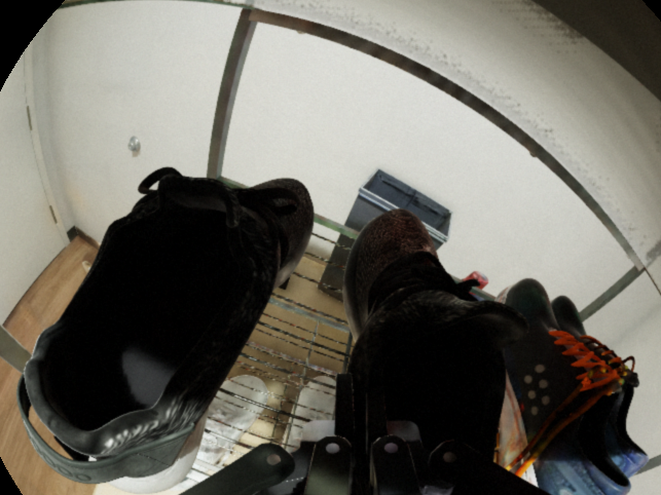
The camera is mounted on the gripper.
**Identify whether the end effector should move up or down in the wrist image to point at the shoe seen at column 594, row 398.
[A] up
[B] down**
[B]

**Up or down relative to the camera picture to get the arm pointing at the dark shoe seen at column 179, row 293?
[A] down
[B] up**
[B]

**How far does the hand have to reach forward to get level with the shoe seen at column 594, row 398? In cm, please.**
0.7 cm

